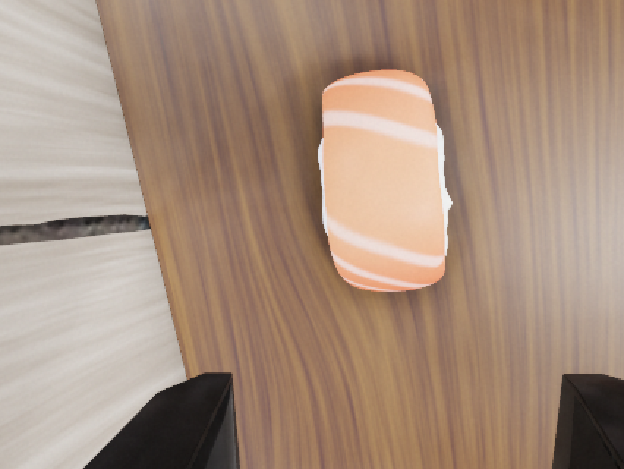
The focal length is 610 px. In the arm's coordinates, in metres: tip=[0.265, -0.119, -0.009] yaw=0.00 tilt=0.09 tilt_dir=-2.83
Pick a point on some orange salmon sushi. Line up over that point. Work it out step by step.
Orange salmon sushi: pixel (403, 217)
Spot straight below the gripper: (407, 280)
Offset right in the image ≈ -0.001 m
Offset up in the image ≈ 0.021 m
Image right, in the arm's axes = (cos(yaw), sin(yaw)) = (cos(0.00), sin(0.00)) = (1.000, 0.000)
Image up, in the arm's axes = (-sin(yaw), cos(yaw)) = (0.000, 1.000)
Move = offset right × image right + offset up × image up = -0.001 × (1.000, 0.000) + 0.021 × (0.000, 1.000) = (-0.001, 0.021) m
New position = tip + move = (0.265, -0.119) + (-0.001, 0.021) = (0.264, -0.098) m
Length of the move = √((-0.001)² + 0.021²) = 0.021 m
Already lined up (within 0.02 m)? 0.021 ≥ 0.02, so no
